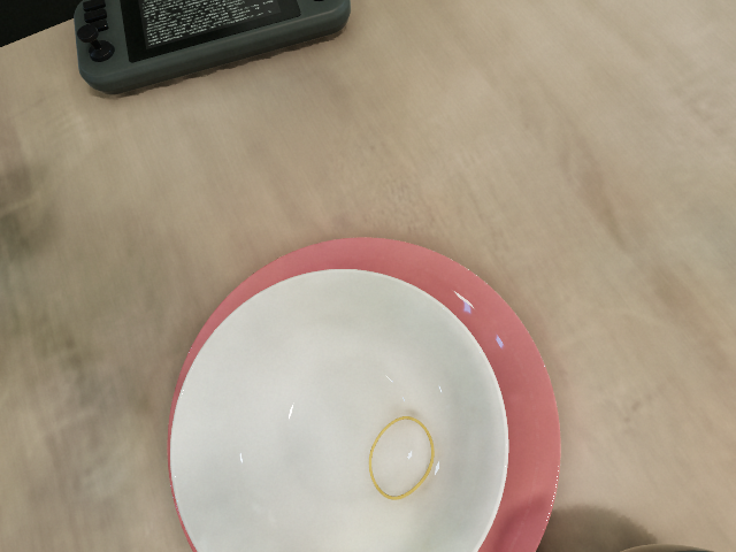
Which is the far one, the white dish seen at x=301, y=350 or the point at x=382, y=14? The point at x=382, y=14, I'd say.
From the camera, how far is the point at x=478, y=408? Give it in metres. Round it. 0.22 meters from the camera.
How far away does the point at x=192, y=329 sit from the point where this was shot? Give it in metres. Round it. Roughly 0.29 meters.
How far is the point at x=78, y=462 from me, looking through this camera? Give it in metres. Round it. Somewhere near 0.27 meters.
State how much farther from the camera the point at x=390, y=139 is than the point at x=714, y=346. Give it in metres. Round it. About 0.06 meters further away.
